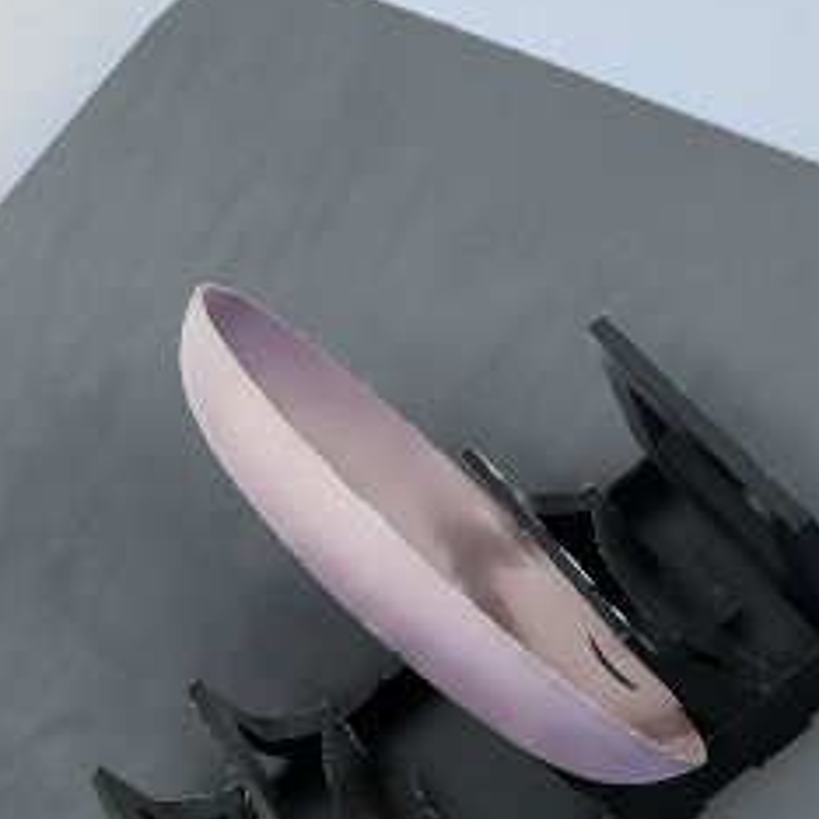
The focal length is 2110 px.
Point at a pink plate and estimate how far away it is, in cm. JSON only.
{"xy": [393, 523], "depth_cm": 68.3}
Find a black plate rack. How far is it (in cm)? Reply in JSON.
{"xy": [418, 817], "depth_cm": 68.2}
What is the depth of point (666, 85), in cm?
124.8
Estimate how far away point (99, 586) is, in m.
0.855
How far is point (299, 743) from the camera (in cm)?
70.6
